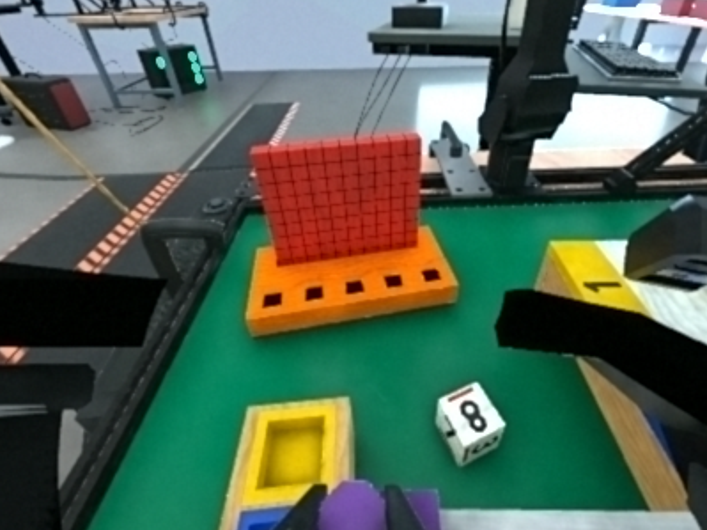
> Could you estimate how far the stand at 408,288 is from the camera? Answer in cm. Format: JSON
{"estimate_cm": 31.5}
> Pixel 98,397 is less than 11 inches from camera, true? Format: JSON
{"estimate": false}
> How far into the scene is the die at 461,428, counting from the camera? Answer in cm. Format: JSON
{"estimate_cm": 22.6}
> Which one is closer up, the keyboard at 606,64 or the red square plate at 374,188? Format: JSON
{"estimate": "red square plate"}
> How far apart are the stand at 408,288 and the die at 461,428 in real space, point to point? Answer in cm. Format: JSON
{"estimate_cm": 12.1}
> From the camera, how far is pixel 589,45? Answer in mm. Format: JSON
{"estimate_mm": 869}
